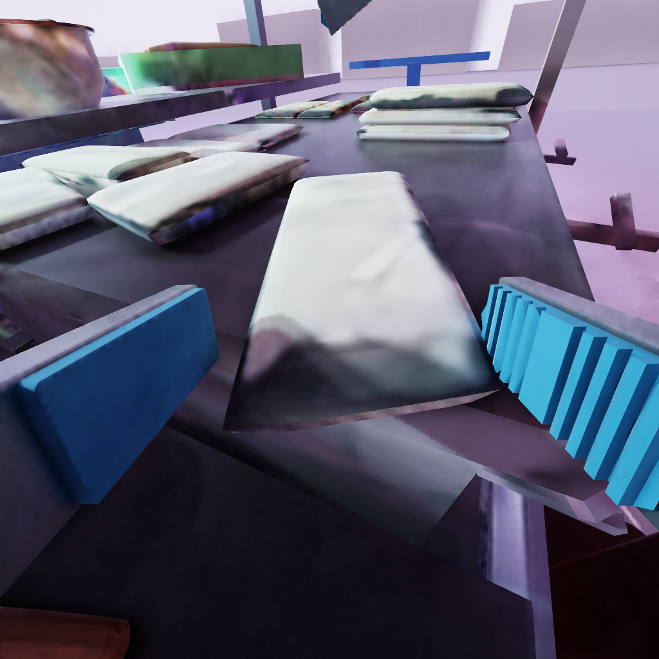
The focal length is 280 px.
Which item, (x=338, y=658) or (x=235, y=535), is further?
(x=235, y=535)

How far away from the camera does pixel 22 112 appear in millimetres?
328

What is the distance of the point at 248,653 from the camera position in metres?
0.147

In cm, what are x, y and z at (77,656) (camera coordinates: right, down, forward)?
(-11.8, 15.3, 13.3)

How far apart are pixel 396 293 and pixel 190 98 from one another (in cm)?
60.0

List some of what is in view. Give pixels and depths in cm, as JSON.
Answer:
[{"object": "whitish packet", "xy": [504, 134], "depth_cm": 29.8}, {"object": "green rectangular tray", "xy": [194, 73], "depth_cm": 59.8}]

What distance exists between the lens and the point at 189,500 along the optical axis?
20.2 centimetres

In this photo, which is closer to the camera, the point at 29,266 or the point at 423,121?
the point at 29,266

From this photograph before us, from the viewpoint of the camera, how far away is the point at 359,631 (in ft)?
0.495

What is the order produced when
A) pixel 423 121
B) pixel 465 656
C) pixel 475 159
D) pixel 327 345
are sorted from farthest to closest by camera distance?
pixel 423 121
pixel 475 159
pixel 465 656
pixel 327 345

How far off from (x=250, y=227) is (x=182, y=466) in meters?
0.186

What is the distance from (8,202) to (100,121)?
28.1cm

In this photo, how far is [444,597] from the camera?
0.158 m

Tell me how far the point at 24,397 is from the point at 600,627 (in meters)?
0.681

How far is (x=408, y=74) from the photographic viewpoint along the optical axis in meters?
1.232

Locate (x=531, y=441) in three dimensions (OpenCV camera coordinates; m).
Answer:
(0.057, 0.032, 0.081)

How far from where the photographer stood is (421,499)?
183 mm

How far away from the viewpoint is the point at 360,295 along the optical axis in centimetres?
8.7
